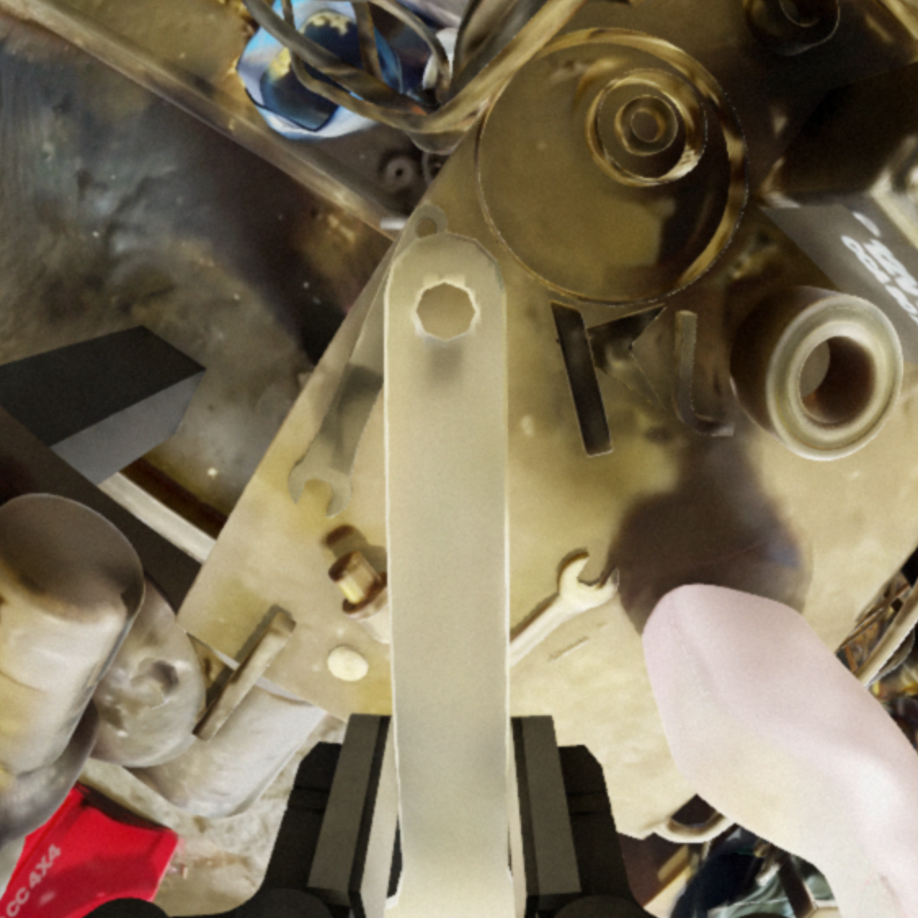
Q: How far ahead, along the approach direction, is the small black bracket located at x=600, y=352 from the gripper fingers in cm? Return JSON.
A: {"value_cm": 17.0}
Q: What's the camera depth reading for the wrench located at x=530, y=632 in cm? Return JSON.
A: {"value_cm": 27.8}
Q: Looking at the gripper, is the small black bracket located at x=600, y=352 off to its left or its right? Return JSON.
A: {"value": "right"}
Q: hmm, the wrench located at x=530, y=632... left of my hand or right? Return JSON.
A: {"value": "right"}
